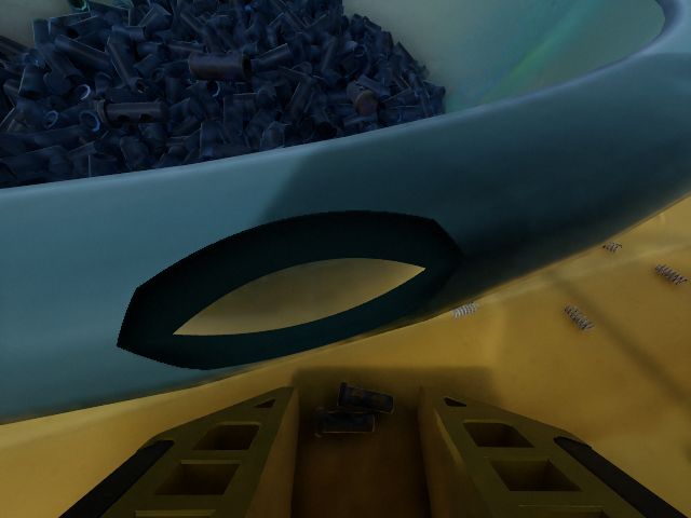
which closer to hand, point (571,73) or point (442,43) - point (571,73)
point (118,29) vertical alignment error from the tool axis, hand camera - up: 12.4 centimetres
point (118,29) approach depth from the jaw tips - 10.4 centimetres
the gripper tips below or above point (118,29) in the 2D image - below
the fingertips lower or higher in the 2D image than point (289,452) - higher
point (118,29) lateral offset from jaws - left: 11.5 centimetres
